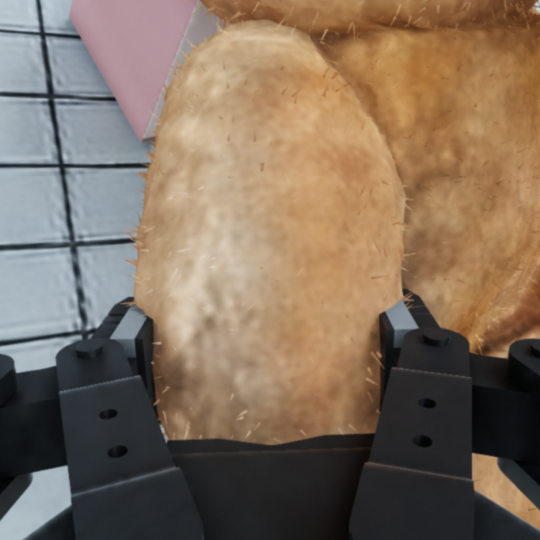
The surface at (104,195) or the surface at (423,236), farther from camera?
surface at (104,195)

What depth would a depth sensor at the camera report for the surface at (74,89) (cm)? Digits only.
28.6

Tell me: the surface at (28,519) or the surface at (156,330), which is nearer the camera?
surface at (156,330)

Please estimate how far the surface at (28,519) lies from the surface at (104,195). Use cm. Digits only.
13.0

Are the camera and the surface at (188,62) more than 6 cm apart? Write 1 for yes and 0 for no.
1

